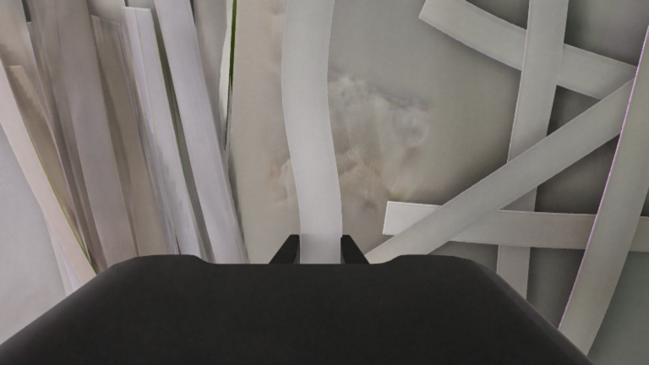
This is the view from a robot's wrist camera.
In terms of distance to the camera, which is greater: the greyish-taupe strip @ (73,48) or the white strip @ (320,239)? Use a full sentence.

Between the greyish-taupe strip @ (73,48) and the white strip @ (320,239), the object deeper in the scene is the greyish-taupe strip.

Where along the depth axis is the cream-white strip @ (34,173), counting from the camera? Use a full sentence.

As far as I can tell, the cream-white strip @ (34,173) is 179 mm from the camera.

Estimate the true distance between the greyish-taupe strip @ (73,48) and the white strip @ (320,239). Use a full sentence.

distance from the greyish-taupe strip @ (73,48) to the white strip @ (320,239) is roughly 173 mm

So how far away from us is the grey-beige strip @ (109,48) in this picture? Use a full sentence.

From the lens, the grey-beige strip @ (109,48) is about 179 mm away.

Tell me if pixel (185,45) is nearer to the camera than 400 mm.

Yes.

Quick one: depth of pixel (168,280)? Tell me briefly.

The image puts pixel (168,280) at a depth of 27 mm.

Which one is deeper in the image, pixel (25,351) or pixel (588,63)? Use a full sentence.

Seen from the camera, of pixel (588,63) and pixel (25,351) the further one is pixel (588,63).

Depth of pixel (329,34) from the viewer? Use a full sentence.

From the viewpoint of this photo, pixel (329,34) is 128 mm away.

